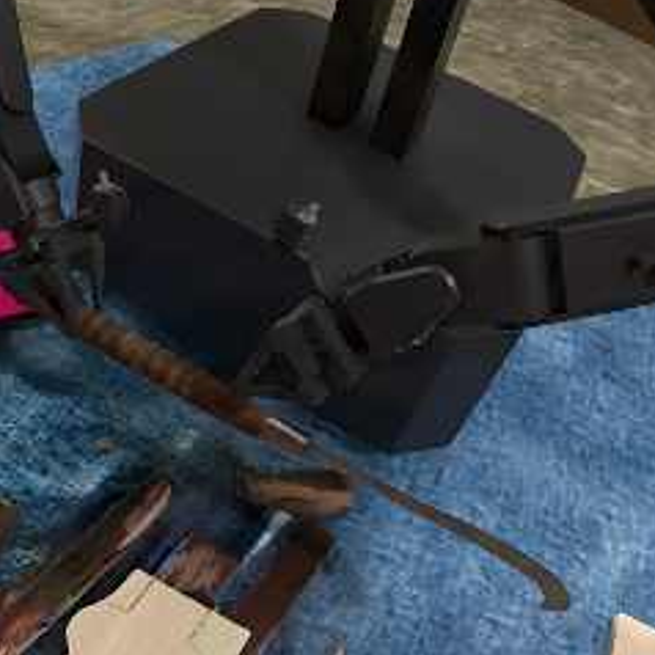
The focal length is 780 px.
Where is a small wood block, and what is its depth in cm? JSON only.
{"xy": [312, 499], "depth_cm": 78.5}
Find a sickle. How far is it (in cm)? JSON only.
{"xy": [141, 364], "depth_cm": 69.1}
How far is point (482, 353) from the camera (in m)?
0.779
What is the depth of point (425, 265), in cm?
52.9
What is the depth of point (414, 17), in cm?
88.9
